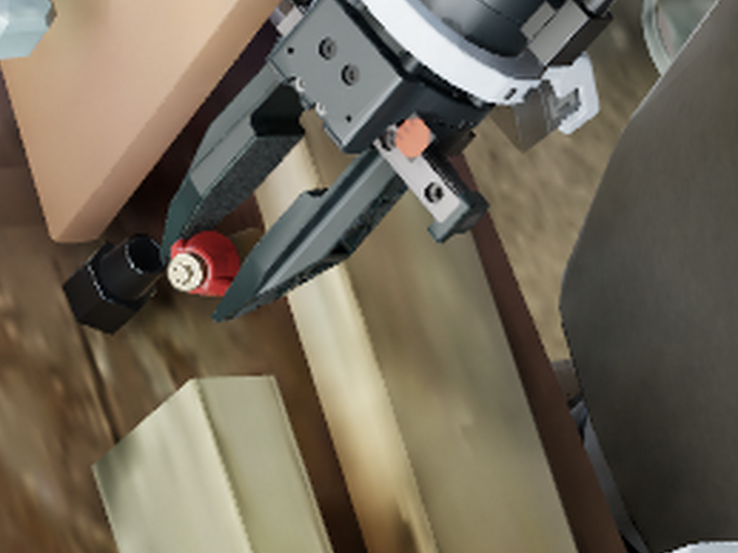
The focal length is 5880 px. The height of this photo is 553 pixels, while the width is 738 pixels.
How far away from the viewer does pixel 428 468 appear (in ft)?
5.922

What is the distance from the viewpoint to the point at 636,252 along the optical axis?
1.938 m

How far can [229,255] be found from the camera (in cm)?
165.3

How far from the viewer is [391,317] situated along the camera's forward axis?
5.996ft

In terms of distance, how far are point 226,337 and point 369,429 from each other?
0.177ft

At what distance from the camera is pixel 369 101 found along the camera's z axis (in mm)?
1594

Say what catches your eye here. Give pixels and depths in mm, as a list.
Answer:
- dark hex fitting (126,263): 1780 mm

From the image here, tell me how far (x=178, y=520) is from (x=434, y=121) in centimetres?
19.0

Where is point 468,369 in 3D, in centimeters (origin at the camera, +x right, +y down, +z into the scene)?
(3.1, 2.9, 183.5)

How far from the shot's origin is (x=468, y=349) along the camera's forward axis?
1.840m

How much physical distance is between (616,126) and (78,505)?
1.536m

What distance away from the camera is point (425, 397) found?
5.968 ft

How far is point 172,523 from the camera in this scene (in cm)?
173.9

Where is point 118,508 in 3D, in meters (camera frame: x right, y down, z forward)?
(-0.075, 0.070, 1.760)
